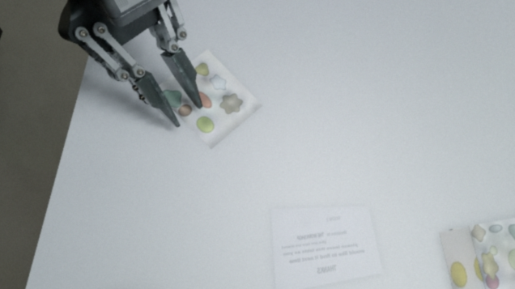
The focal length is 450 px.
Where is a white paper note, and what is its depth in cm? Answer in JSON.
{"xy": [305, 240], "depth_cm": 42.7}
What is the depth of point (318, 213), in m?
0.438
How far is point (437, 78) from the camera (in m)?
0.520
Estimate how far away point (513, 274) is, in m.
0.464
